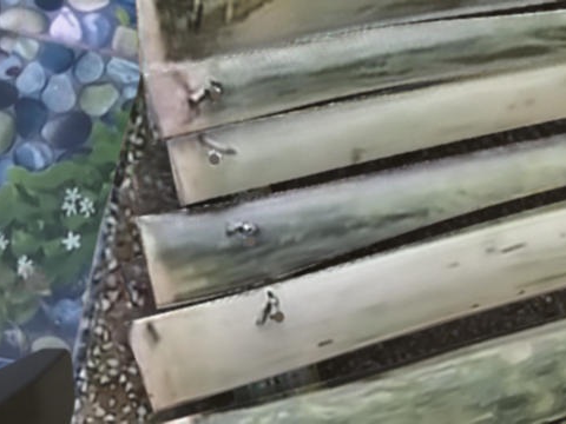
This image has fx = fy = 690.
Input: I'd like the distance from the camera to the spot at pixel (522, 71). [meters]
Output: 0.289
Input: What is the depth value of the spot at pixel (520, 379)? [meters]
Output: 0.276
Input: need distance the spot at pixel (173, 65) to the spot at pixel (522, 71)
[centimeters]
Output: 14.5
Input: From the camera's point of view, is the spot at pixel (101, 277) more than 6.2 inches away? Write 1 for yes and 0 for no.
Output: 1
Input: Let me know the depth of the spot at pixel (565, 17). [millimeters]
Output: 296
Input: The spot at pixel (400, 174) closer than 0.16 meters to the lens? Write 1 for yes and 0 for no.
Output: 0
